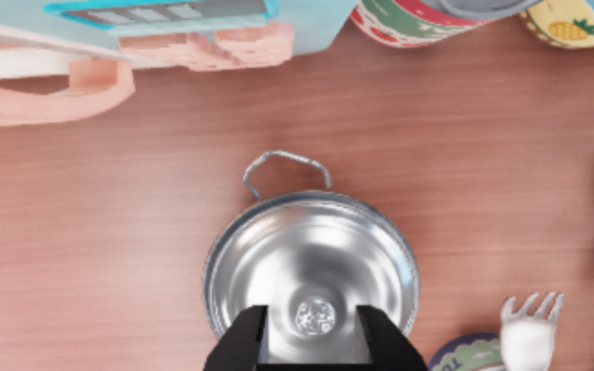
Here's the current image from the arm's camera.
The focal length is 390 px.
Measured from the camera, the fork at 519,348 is 0.182 m away.
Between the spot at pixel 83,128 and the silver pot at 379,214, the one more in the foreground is the silver pot at 379,214.
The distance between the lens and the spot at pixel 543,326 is 0.180 m.
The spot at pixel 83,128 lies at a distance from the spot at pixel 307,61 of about 0.114 m.
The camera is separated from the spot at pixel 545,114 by 0.190 m.
